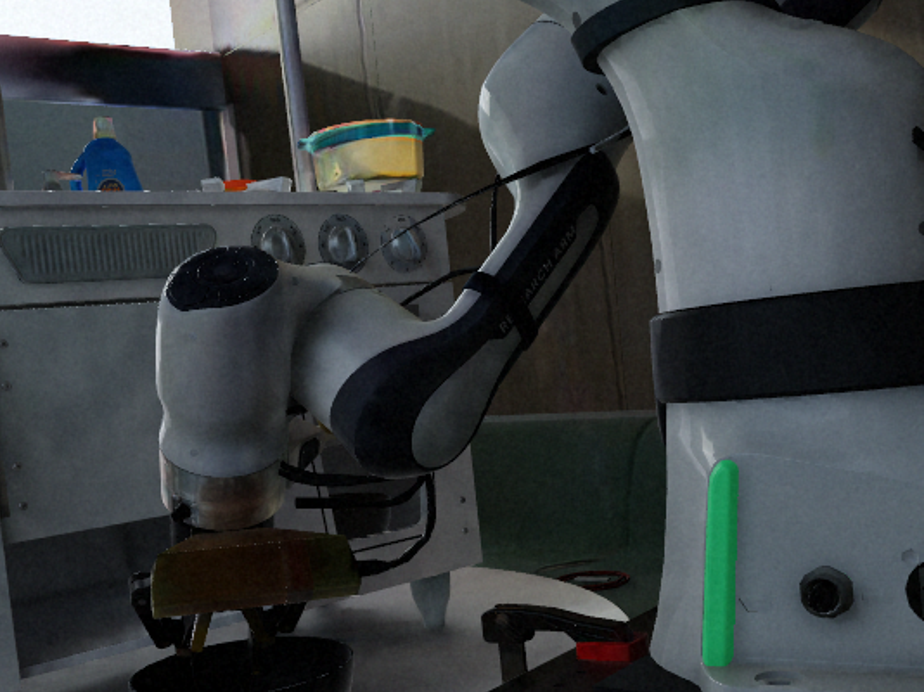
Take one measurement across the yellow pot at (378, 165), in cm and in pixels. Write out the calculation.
Actual size ≈ 11.9 cm
Edge pixels: (311, 155), (421, 155)
Apparent size = 421 − 311 = 110 px
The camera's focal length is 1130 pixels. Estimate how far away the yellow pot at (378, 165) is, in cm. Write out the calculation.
Distance from the camera = focal length × actual size / apparent size = 1130 × 11.9 / 110 = 122.2 cm
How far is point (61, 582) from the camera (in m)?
1.219
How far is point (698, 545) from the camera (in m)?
0.420
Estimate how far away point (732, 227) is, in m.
0.411
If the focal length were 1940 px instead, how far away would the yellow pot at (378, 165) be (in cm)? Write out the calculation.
Distance from the camera = focal length × actual size / apparent size = 1940 × 11.9 / 110 = 209.9 cm
